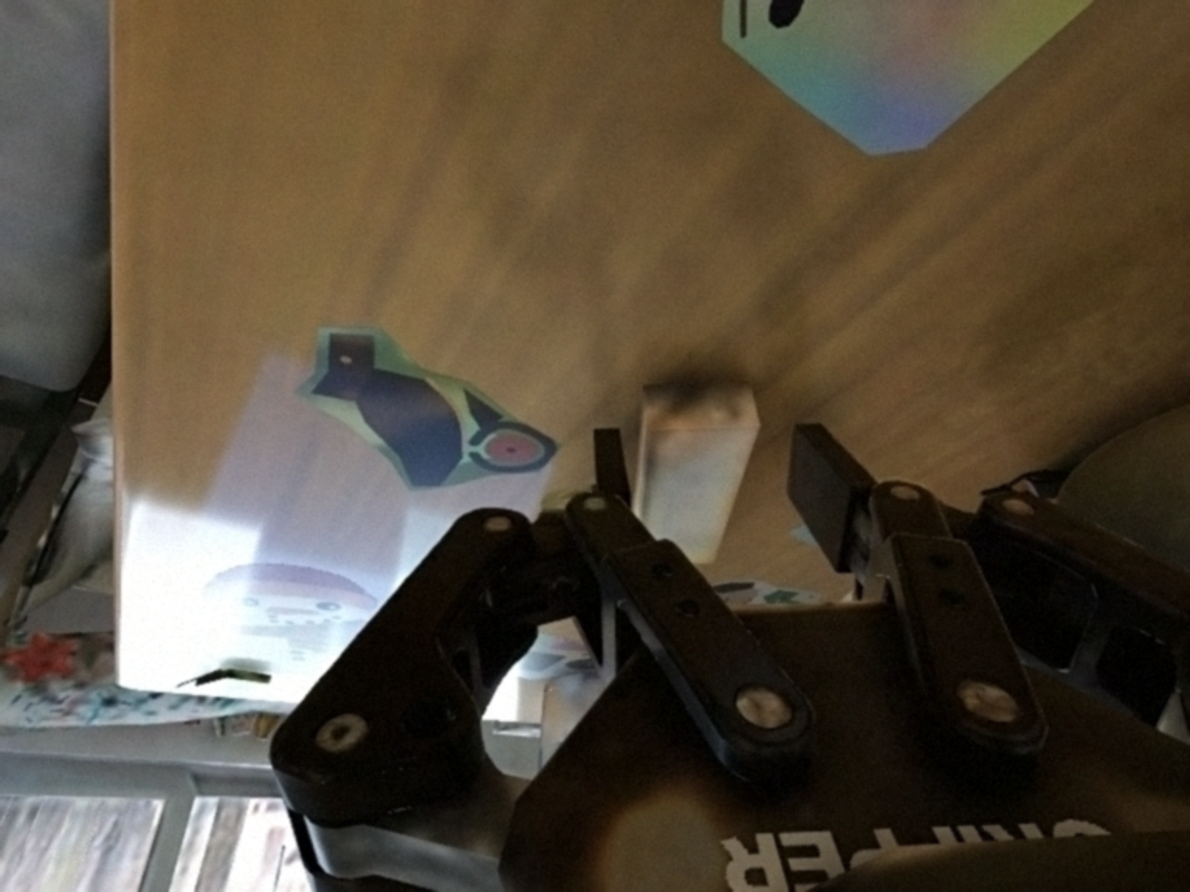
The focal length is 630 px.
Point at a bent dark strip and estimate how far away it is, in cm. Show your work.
Location: (237, 680)
Edge pixels: (193, 678), (269, 683)
Span in the image = √((269 - 193)² + (683 - 678)²) = 76 px
Physical span ≈ 3.9 cm
Depth = focal length × physical span / span in the image = 630 × 3.9 / 76 = 32.3 cm
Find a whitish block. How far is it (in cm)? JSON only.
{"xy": [684, 446], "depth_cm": 15.1}
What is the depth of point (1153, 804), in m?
0.066
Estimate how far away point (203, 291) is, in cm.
12.6
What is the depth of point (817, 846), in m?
0.062
